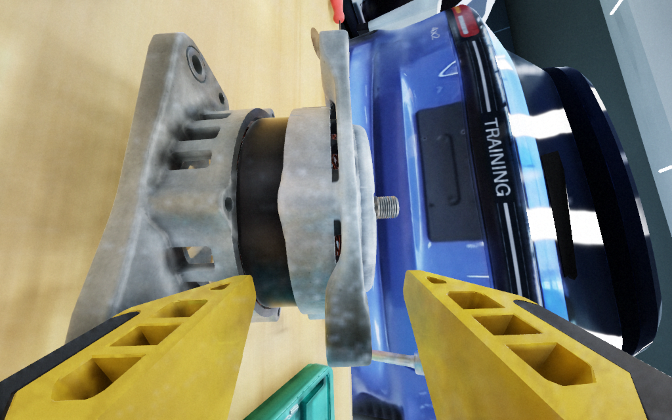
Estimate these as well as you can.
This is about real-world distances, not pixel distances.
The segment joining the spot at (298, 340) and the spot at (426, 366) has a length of 229 mm.
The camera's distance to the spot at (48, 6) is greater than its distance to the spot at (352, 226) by 28 mm.
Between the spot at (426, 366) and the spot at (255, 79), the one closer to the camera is the spot at (426, 366).
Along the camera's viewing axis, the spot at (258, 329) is 213 mm out.
